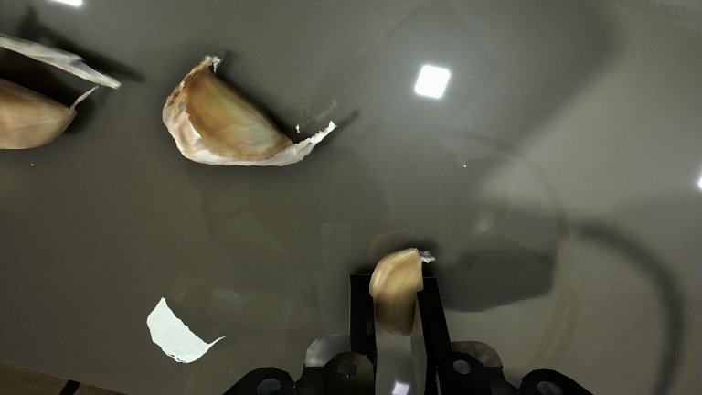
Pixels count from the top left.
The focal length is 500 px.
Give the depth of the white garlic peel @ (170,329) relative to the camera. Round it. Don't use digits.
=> seventeen centimetres
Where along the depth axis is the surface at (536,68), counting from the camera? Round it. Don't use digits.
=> thirteen centimetres
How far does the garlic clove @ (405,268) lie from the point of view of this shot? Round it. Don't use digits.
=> fifteen centimetres
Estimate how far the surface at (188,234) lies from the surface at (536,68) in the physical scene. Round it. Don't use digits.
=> eleven centimetres
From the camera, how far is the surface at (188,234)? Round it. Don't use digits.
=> sixteen centimetres
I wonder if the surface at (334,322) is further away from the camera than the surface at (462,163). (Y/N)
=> Y
